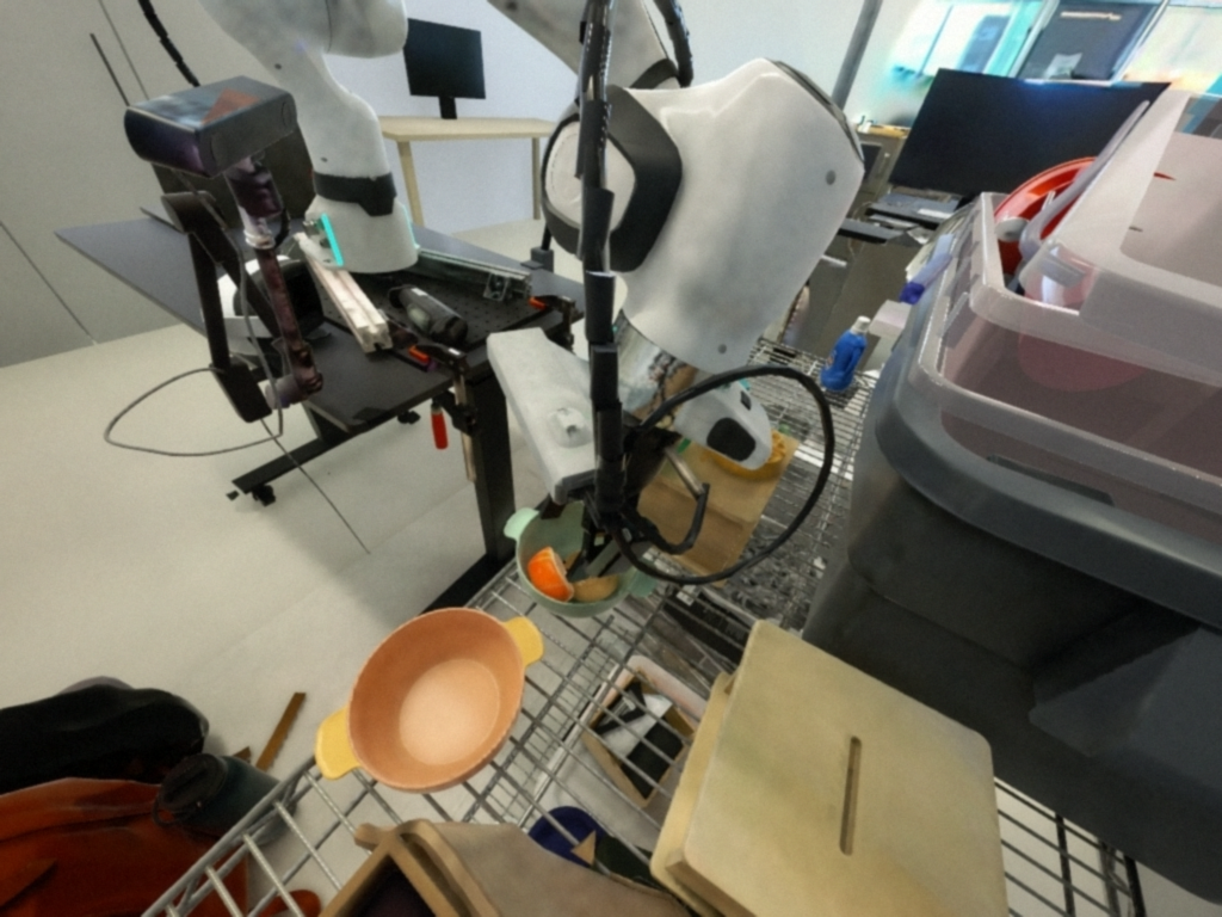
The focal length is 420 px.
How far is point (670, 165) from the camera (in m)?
0.21
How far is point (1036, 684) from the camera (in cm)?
24.1
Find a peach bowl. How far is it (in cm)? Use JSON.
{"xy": [458, 681], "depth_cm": 34.9}
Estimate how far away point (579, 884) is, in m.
0.23
